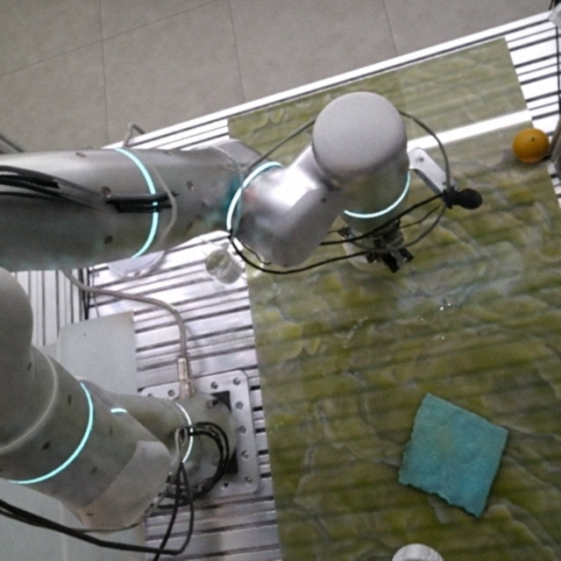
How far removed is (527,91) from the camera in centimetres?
105.7

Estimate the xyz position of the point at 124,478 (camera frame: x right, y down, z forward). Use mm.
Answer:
(-165, 210, 578)

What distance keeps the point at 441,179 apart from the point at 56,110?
84.92 inches

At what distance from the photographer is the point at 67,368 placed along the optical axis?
3.728 feet

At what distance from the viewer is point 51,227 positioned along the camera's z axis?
399 mm

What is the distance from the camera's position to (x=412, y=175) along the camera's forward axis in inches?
42.22

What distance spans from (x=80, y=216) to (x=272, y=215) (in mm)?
222

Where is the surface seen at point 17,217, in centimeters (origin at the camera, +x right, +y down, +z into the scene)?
(-18.3, -4.4, 38.0)

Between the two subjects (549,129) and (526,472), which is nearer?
(526,472)

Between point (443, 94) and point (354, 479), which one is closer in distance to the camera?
point (354, 479)

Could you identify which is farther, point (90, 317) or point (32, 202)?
point (90, 317)

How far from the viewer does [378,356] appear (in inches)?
39.27

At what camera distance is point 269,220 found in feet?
1.908

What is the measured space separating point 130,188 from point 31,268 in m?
0.099

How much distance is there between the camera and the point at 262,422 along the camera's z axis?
1.022 metres

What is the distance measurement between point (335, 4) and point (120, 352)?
1.690m

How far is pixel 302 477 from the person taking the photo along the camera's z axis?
3.202 ft

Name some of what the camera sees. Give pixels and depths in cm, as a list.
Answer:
- orange (529, 145): 97.3 cm
- blue cloth (460, 438): 91.8 cm
- clear cup (231, 268): 105.5 cm
